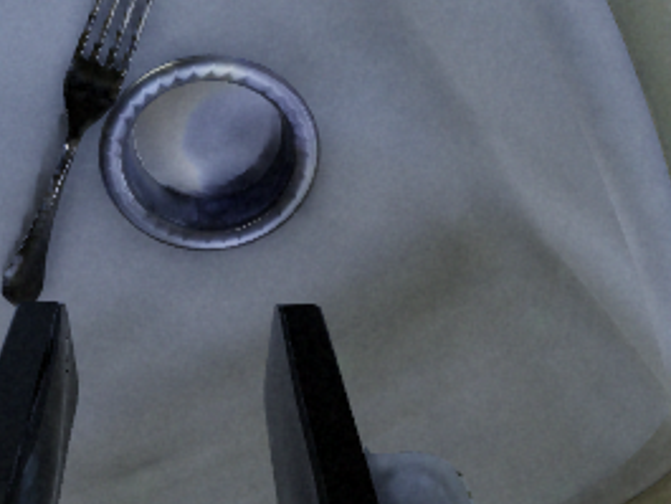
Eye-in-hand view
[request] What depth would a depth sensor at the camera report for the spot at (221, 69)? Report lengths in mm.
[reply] Somewhere near 261mm.
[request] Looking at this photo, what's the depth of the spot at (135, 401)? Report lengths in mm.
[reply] It's about 383mm away.
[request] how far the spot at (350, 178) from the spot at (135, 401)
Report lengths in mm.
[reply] My estimate is 212mm.
